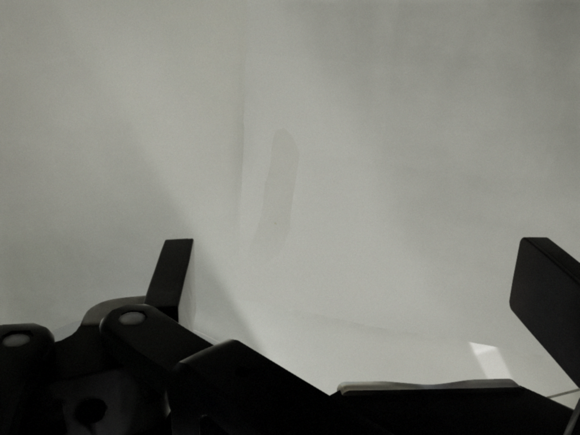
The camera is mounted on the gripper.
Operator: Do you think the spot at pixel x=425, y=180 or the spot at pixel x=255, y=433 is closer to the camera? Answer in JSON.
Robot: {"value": "spot at pixel x=255, y=433"}
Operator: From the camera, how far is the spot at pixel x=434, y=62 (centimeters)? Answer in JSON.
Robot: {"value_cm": 25.7}
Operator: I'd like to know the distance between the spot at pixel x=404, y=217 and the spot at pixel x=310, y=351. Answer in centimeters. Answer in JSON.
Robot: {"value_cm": 9.6}
